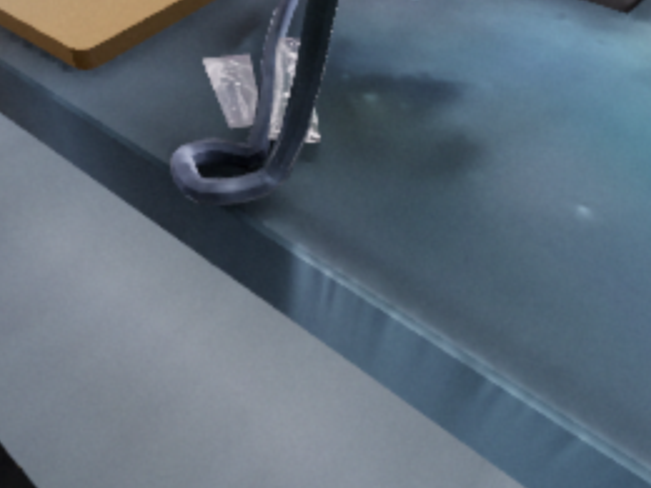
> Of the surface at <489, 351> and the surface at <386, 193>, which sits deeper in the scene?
surface at <386, 193>
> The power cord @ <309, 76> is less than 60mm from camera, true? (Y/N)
N
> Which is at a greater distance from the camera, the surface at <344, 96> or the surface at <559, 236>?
surface at <344, 96>
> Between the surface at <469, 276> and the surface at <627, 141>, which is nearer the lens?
surface at <469, 276>
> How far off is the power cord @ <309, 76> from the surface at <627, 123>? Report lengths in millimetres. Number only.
112
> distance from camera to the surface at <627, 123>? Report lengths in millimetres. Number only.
189
